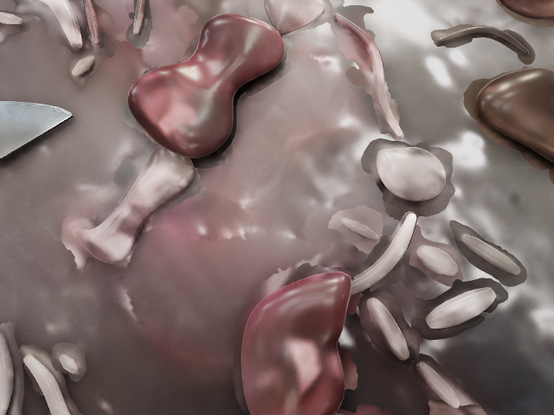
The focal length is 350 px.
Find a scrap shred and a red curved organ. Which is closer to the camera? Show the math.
Scrap shred: pixel (352, 30), depth ≈ 17.9 cm
Red curved organ: pixel (314, 305), depth ≈ 15.2 cm
Comparison: 15.2 < 17.9
Closer to the camera: red curved organ
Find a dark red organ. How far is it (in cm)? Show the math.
Location: (253, 53)
Edges: (161, 146), (254, 18)
Apparent size = √((254 - 161)² + (146 - 18)²) = 158 px
Actual size ≈ 7.7 cm
Distance from the camera = focal length × actual size / apparent size = 350 × 7.7 / 158 = 17.1 cm
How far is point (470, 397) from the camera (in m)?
0.16
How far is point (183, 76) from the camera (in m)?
0.17
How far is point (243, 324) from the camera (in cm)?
16.4
